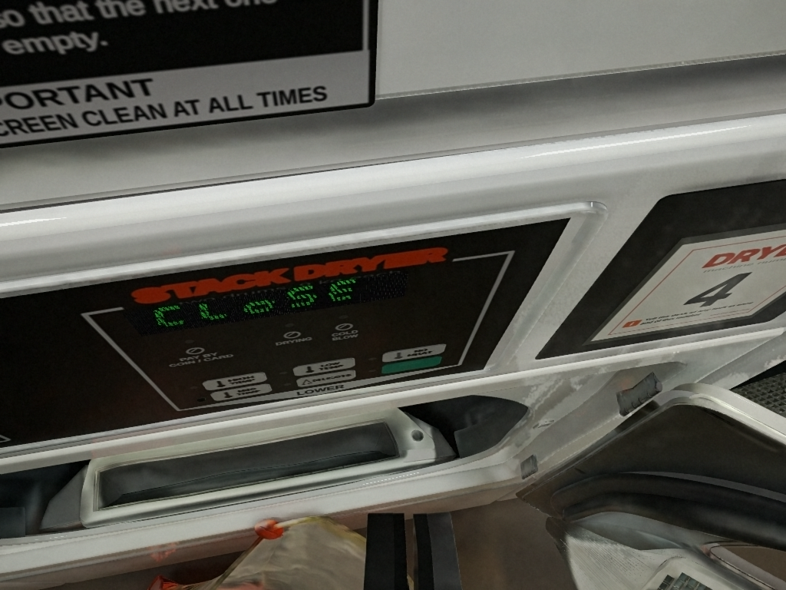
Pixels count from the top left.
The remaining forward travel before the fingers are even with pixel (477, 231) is 2.4 in.
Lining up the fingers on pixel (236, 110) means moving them 1.2 in to the left and 3.3 in up.
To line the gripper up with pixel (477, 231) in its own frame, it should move 0.7 in to the right and 2.1 in up.
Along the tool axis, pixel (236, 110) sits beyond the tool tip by 0.3 in.
